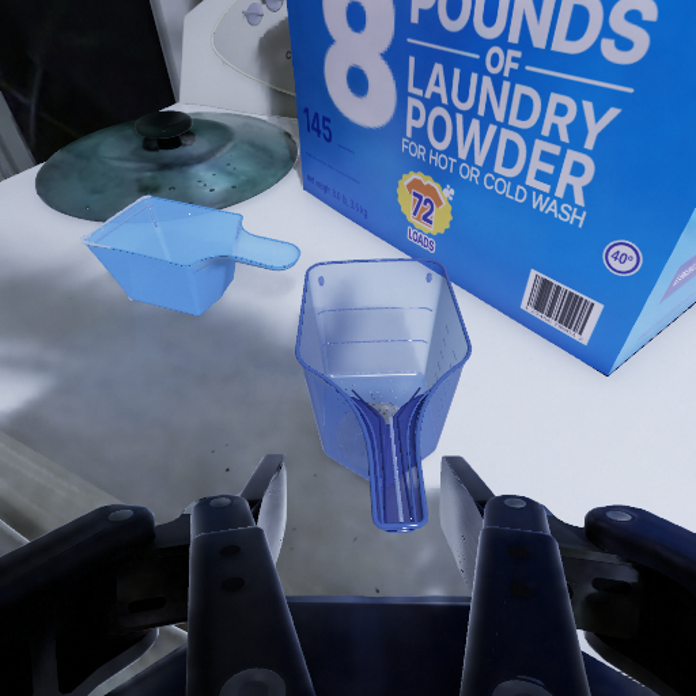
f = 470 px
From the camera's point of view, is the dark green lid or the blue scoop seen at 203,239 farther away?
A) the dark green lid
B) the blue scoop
A
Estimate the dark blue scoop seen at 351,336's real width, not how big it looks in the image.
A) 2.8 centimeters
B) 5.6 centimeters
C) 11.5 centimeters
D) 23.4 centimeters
B
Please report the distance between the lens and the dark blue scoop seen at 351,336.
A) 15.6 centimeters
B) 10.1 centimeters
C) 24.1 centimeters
C
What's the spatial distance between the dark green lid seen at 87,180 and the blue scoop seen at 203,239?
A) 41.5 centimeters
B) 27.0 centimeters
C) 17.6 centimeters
C
